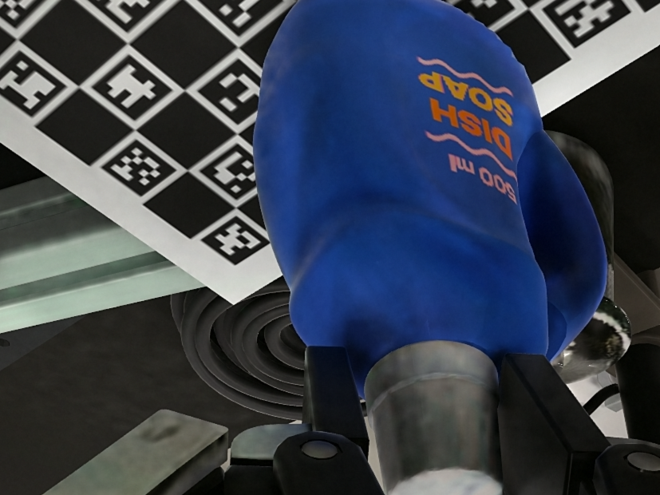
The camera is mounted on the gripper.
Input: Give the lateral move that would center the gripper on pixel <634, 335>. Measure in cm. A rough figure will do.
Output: right 12cm
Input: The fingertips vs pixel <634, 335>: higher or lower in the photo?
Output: lower
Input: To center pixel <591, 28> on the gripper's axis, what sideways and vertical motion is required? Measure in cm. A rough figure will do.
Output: right 5cm; up 6cm
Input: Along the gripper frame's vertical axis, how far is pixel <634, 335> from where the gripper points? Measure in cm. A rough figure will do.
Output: down 7cm
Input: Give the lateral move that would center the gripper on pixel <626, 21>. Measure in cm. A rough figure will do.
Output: right 6cm
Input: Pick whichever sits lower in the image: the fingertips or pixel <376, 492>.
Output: pixel <376, 492>
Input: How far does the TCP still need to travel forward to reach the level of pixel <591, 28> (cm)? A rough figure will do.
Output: 9cm
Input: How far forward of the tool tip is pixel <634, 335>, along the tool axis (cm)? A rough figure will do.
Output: 21cm
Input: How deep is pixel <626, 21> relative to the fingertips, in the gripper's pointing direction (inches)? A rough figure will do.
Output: 4in
